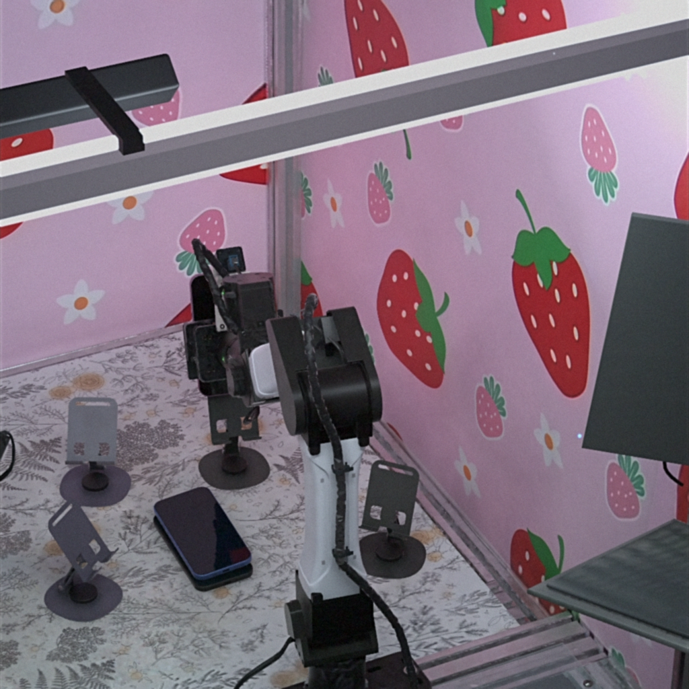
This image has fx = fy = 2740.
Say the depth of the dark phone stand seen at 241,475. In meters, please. It's roughly 3.28 meters from the lens.
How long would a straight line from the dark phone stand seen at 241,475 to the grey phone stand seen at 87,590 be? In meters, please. Looks like 0.28 meters.
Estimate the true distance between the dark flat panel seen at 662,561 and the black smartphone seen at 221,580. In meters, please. roughly 0.73 meters
